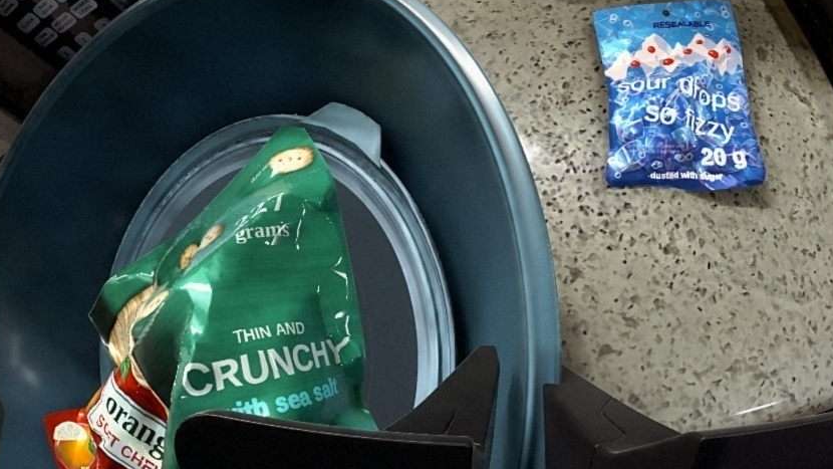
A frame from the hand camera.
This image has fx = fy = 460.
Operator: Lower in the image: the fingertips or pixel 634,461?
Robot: Pixel 634,461 is lower in the image.
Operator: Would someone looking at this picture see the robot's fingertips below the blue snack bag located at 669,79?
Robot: Yes.
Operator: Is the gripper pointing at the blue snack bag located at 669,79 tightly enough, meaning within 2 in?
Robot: no
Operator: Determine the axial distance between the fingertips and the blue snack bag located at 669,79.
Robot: Looks like 124 mm.
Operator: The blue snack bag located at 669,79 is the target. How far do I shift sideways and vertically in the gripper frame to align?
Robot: You'd move 94 mm to the right and 85 mm up.
